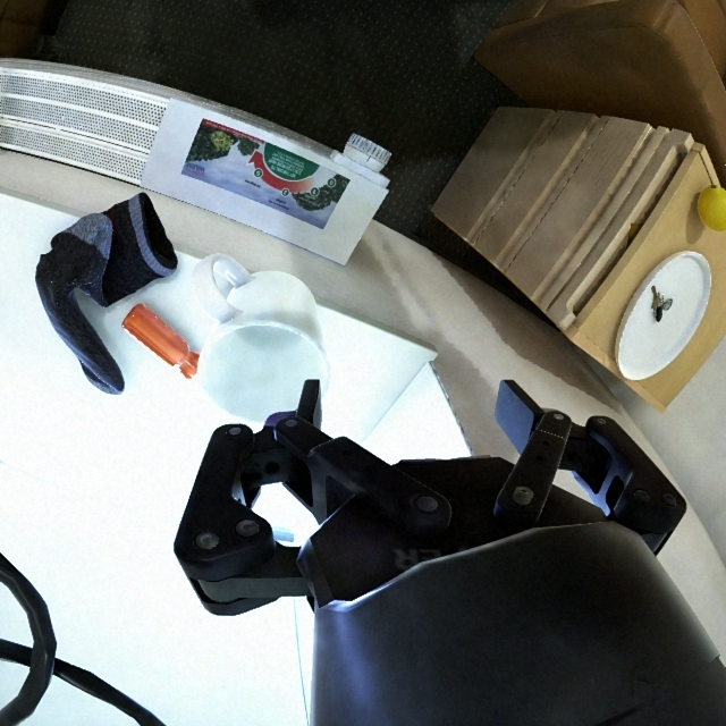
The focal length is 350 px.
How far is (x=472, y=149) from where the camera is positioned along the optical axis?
0.83 metres

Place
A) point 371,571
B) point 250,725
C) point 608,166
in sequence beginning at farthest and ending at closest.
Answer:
point 608,166, point 250,725, point 371,571

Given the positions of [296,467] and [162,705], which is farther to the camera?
[162,705]

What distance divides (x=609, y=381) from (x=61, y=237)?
4.523ft

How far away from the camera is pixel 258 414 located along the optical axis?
263 millimetres

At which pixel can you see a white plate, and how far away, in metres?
[636,329], 0.463 metres

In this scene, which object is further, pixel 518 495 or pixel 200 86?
pixel 200 86

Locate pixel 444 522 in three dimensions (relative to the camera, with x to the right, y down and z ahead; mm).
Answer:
(18, 35, 72)

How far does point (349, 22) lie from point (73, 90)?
2.485 ft

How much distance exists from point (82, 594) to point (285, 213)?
0.56 meters

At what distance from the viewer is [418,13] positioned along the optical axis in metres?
0.62

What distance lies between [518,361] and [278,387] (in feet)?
1.49

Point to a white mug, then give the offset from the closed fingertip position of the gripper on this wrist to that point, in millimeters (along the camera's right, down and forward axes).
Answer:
[262,315], offset (-85, -40, 34)

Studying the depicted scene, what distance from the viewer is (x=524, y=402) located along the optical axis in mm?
137

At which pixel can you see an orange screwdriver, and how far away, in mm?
(155, 342), 280 mm

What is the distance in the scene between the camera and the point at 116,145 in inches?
12.06

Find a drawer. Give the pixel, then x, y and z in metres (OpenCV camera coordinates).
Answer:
(576, 213), at (0.350, -0.244, 0.471)

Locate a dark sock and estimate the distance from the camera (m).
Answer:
[111,253], 0.237 m

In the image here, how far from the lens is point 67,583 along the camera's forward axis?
10.63 inches

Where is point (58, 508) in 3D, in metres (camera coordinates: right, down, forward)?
(-0.419, 0.201, 0.330)

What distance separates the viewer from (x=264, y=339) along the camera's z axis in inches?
12.65

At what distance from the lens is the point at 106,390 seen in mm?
293
